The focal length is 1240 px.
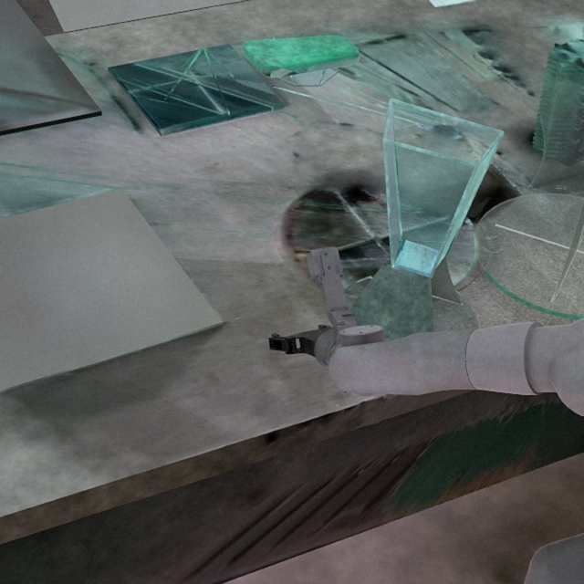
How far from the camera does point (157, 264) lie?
6.698ft

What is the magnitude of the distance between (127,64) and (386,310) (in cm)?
89.1

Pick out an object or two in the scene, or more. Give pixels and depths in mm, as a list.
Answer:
- large grey panel [87,250]: 2058 mm

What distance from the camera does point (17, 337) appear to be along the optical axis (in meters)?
1.891

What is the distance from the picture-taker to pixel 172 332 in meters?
1.919

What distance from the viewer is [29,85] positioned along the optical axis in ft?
7.867

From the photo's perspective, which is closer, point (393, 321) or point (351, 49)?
point (393, 321)

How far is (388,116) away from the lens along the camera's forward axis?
1806 millimetres

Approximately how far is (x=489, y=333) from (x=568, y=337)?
0.341ft

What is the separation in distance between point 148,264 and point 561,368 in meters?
0.808

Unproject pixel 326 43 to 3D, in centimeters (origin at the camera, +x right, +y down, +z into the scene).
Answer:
(6.6, -47.7, 237.7)

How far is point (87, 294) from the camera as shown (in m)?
1.975

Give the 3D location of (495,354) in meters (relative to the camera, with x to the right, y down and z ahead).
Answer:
(0.251, 0.077, 1.525)

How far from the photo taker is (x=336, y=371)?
1.638 m

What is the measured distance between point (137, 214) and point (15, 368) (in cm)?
41.3

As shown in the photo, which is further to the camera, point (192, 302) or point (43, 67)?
point (43, 67)

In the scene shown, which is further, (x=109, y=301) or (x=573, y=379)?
(x=109, y=301)

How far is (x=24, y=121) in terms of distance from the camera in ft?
7.552
